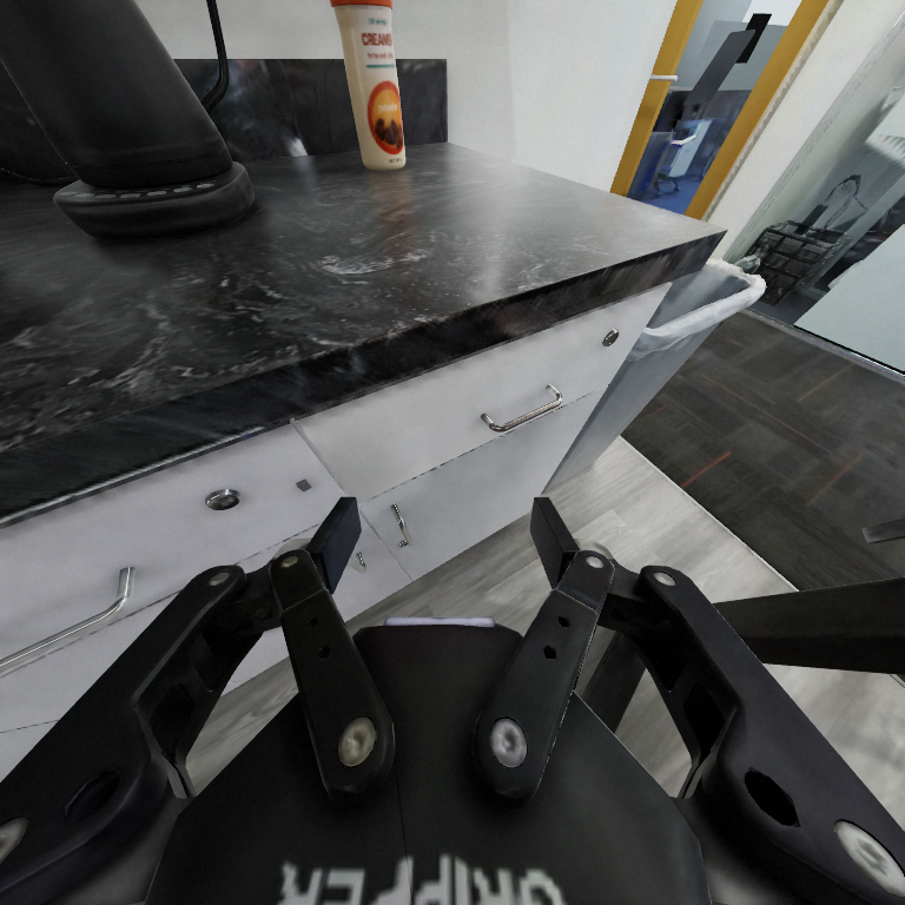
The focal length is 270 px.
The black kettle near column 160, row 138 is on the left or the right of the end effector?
Left

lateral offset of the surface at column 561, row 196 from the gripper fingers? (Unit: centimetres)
14.5 cm right

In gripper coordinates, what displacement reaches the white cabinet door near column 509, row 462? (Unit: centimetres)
10.6 cm right, then 12.6 cm down, then 31.3 cm forward

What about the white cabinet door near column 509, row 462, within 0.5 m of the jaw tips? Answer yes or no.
Yes

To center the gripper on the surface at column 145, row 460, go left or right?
Left

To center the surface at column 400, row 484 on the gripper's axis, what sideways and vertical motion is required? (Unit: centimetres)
6.5 cm left, then 9.5 cm down

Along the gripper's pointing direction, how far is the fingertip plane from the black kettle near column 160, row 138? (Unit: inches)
About 8.4 in

